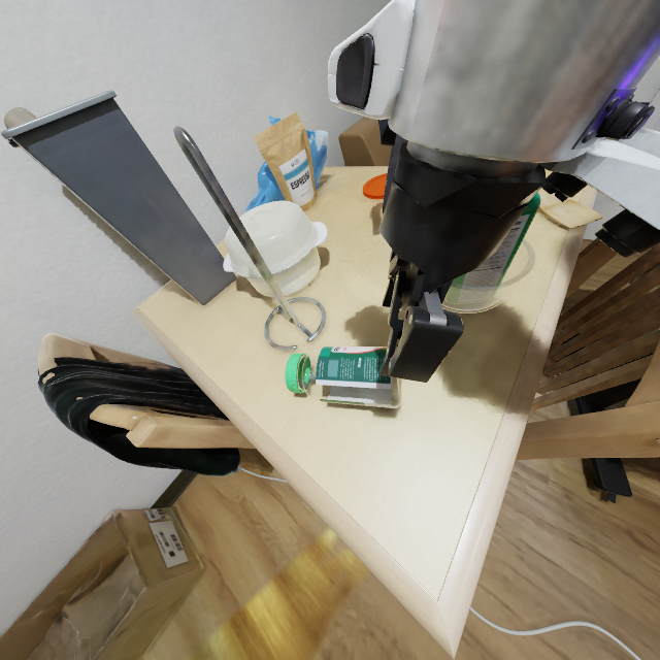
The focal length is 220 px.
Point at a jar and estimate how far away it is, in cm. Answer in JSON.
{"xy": [340, 381], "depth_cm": 27.7}
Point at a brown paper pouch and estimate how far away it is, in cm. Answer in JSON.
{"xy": [279, 145], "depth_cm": 61.4}
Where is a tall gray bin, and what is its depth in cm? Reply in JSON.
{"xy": [85, 159], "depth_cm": 33.0}
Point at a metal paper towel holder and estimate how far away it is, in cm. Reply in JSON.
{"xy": [215, 187], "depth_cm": 24.0}
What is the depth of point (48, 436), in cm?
62.2
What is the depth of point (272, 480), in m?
1.002
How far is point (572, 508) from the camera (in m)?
0.730
